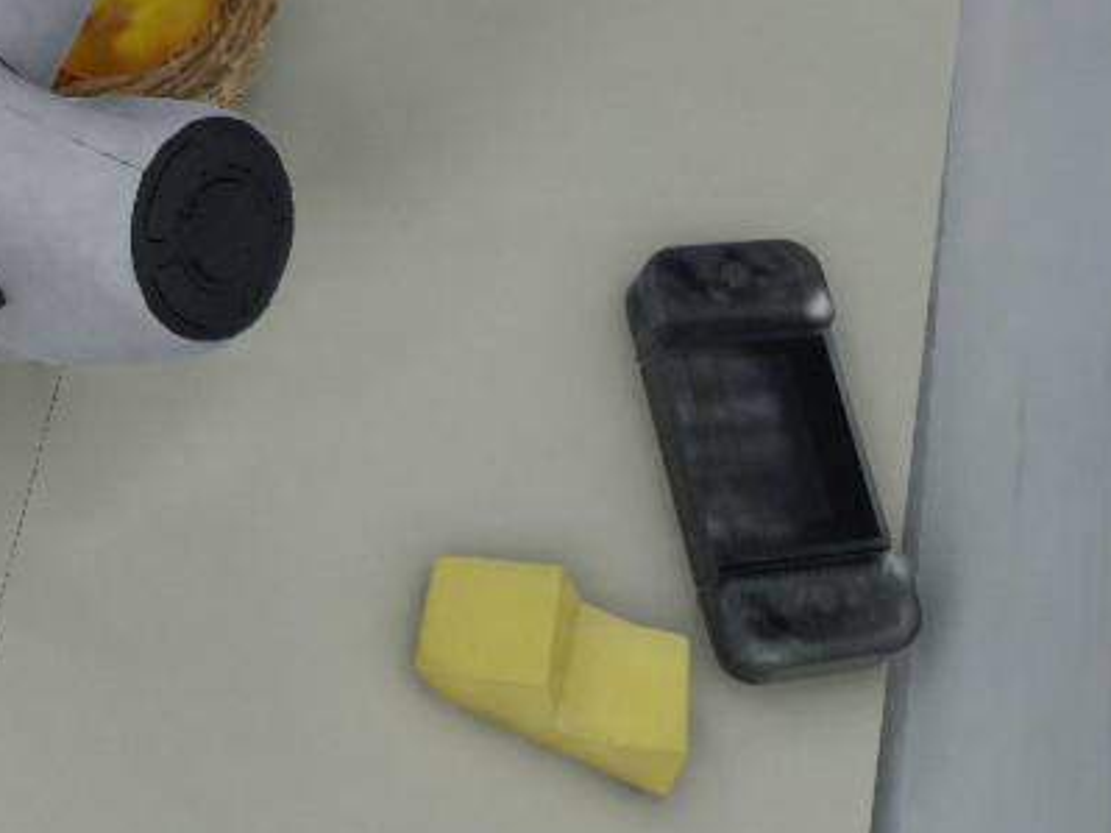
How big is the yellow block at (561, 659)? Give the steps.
Physical span ~ 12.0 cm
Edges: (426, 599), (687, 715)
Span in the image = sqrt((687 - 426)**2 + (715 - 599)**2) = 286 px
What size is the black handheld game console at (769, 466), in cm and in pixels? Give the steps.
Physical span ~ 20.8 cm
Edges: (706, 242), (829, 675)
Span in the image = sqrt((829 - 706)**2 + (675 - 242)**2) = 450 px
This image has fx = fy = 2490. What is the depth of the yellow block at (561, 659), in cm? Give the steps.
Distance = focal length * physical span / span in the image = 2490 * 12.0 / 286 = 104.5 cm
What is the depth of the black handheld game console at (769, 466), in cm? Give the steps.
Distance = focal length * physical span / span in the image = 2490 * 20.8 / 450 = 115.1 cm
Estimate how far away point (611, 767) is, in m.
1.054
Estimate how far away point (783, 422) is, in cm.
112.8
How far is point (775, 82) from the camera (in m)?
1.255
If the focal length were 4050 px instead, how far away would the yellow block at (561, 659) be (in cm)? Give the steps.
Distance = focal length * physical span / span in the image = 4050 * 12.0 / 286 = 169.9 cm
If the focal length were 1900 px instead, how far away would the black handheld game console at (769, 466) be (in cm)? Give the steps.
Distance = focal length * physical span / span in the image = 1900 * 20.8 / 450 = 87.8 cm
